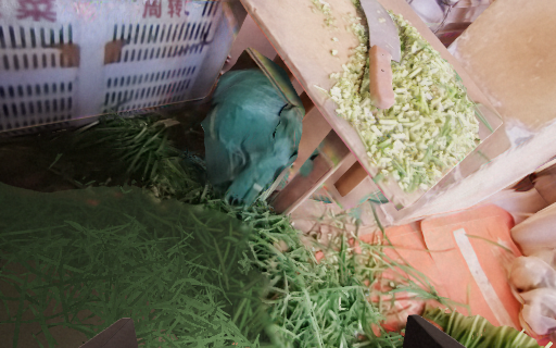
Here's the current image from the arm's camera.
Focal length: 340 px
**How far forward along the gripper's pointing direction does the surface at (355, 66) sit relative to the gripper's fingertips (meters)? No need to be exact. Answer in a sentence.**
Depth-wise, along the approach, the surface at (355, 66) lies in front of the fingers by 0.43 m.

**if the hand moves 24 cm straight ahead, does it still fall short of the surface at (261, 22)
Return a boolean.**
True

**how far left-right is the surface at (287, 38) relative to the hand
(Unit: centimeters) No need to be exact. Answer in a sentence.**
The left/right gap between the gripper fingers and the surface at (287, 38) measures 2 cm to the right.

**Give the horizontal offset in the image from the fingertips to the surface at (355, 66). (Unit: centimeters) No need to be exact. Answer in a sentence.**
The off-center distance of the surface at (355, 66) from the gripper centerline is 12 cm to the right.

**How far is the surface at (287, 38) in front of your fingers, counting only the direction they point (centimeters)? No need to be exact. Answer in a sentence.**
To be level with the surface at (287, 38), the gripper must still advance 41 cm.

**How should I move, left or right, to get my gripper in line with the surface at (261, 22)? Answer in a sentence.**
Aligning the TCP with the surface at (261, 22) requires a shift to the left.

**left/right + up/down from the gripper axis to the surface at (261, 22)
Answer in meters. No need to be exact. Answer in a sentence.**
The in-plane displacement from the gripper axis to the surface at (261, 22) amounts to 0.01 m to the left and 0.11 m up.

